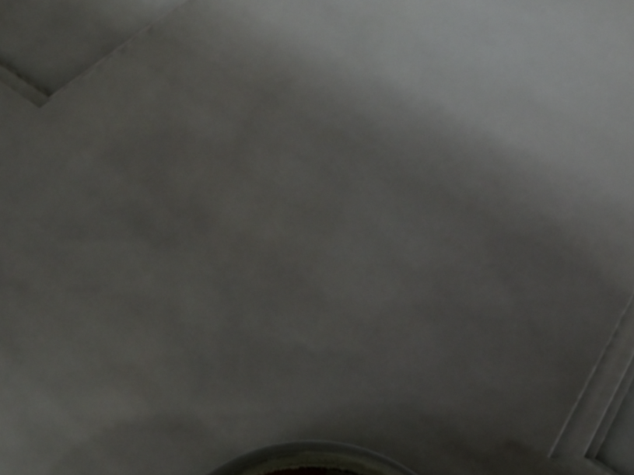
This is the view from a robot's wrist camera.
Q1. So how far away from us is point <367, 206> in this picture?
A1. approximately 17.2 centimetres

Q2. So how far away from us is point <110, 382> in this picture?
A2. approximately 14.4 centimetres

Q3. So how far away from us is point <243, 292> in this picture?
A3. approximately 15.7 centimetres

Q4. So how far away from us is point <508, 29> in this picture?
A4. approximately 21.4 centimetres

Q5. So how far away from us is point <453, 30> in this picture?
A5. approximately 21.4 centimetres

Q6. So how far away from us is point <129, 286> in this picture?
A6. approximately 15.7 centimetres

